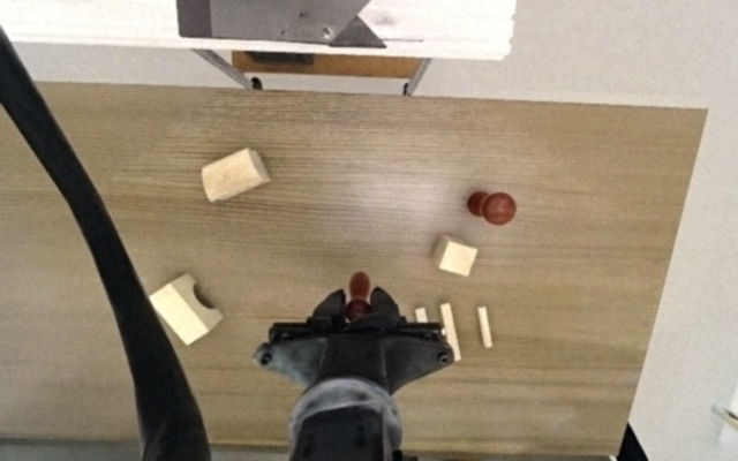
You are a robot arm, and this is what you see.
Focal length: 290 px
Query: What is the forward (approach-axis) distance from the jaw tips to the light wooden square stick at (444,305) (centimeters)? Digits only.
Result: 8.5
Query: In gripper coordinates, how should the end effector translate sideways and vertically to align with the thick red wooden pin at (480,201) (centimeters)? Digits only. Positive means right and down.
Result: +11.1, -7.0
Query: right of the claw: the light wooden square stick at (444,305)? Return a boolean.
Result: True
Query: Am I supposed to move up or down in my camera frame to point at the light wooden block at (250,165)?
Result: up
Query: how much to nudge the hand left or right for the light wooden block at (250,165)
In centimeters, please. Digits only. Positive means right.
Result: -9.7
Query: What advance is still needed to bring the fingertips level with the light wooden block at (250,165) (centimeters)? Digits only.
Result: 6.1
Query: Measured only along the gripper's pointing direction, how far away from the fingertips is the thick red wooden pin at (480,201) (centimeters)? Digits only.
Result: 6.8
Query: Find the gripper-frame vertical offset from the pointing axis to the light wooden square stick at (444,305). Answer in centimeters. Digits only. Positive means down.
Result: +4.1
